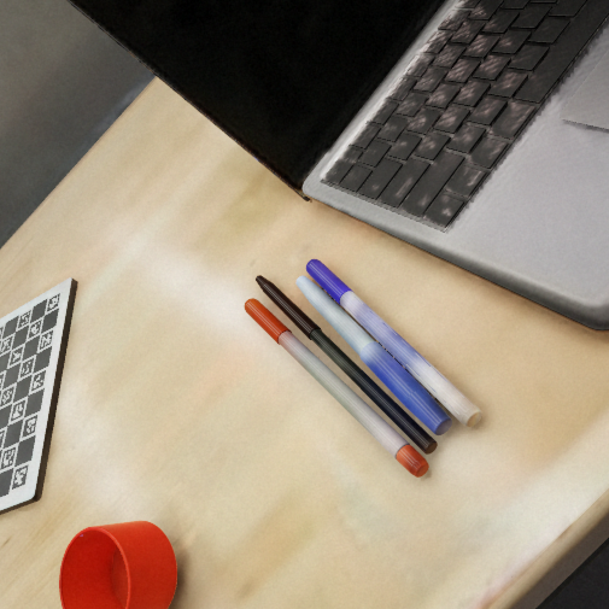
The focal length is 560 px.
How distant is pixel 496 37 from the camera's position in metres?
0.339

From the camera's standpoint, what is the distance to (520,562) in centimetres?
21.8

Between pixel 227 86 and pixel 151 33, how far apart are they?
0.187 ft

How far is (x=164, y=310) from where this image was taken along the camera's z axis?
411 mm

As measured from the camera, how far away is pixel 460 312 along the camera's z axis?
0.283m

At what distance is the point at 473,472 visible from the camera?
24.3 centimetres

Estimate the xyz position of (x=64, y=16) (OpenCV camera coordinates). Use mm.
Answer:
(-301, -361, 684)

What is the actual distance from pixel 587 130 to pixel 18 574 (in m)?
0.426

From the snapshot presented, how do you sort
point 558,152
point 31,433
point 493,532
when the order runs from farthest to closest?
point 31,433, point 558,152, point 493,532

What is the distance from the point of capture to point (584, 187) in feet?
0.879

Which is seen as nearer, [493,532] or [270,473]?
[493,532]

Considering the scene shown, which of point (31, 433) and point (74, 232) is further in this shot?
point (74, 232)

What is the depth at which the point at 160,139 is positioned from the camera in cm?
54.6

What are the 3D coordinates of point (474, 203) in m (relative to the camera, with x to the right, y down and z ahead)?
(0.088, -0.053, 0.296)

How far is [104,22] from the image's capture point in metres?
0.344

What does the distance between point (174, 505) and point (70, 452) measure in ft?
0.384

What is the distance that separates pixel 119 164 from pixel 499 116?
396 mm
